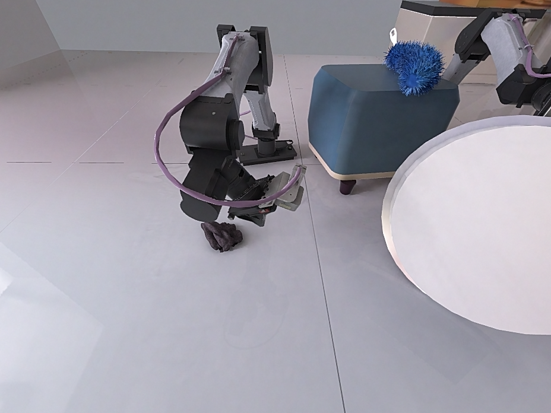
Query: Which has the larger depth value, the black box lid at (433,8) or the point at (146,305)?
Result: The black box lid at (433,8).
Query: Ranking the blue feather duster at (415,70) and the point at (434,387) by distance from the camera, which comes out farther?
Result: The blue feather duster at (415,70).
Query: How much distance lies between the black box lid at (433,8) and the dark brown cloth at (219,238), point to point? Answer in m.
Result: 1.709 meters.
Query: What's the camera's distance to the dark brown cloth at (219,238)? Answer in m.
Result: 0.573 meters.
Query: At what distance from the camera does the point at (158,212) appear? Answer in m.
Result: 0.678 meters.
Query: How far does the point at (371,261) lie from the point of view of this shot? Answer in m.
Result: 0.575 meters.
